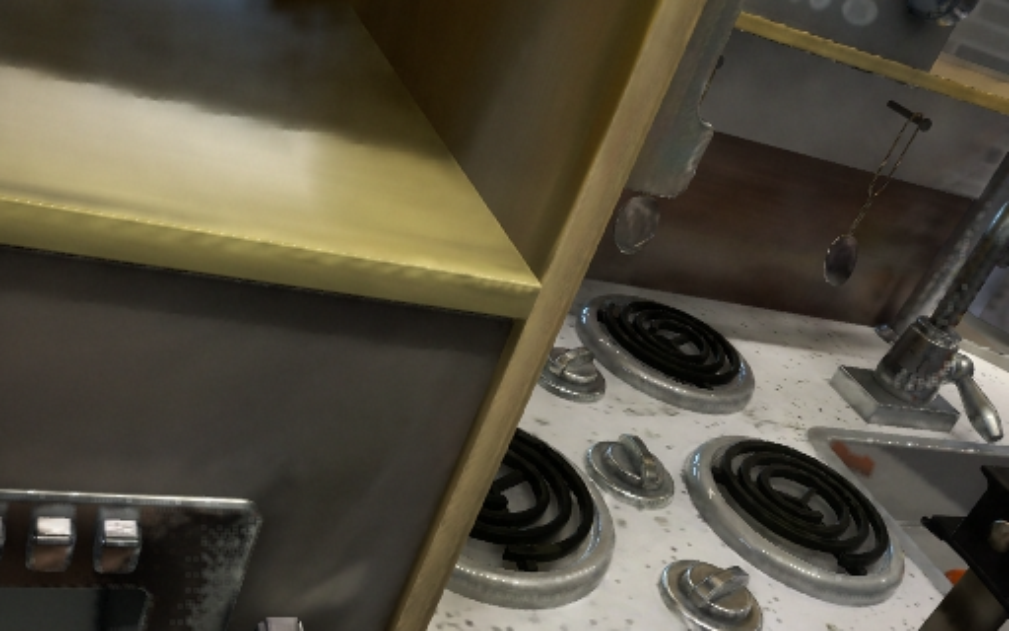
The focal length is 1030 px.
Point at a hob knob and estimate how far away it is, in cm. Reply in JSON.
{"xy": [560, 363], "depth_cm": 62.9}
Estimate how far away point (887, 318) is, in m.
0.949
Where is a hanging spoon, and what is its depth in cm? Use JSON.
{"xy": [840, 261], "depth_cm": 80.5}
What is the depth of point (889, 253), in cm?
90.3
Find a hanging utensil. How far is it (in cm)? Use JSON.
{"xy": [633, 213], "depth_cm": 71.4}
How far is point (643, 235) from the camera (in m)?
0.728
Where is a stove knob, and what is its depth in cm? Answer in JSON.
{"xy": [702, 582], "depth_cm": 48.5}
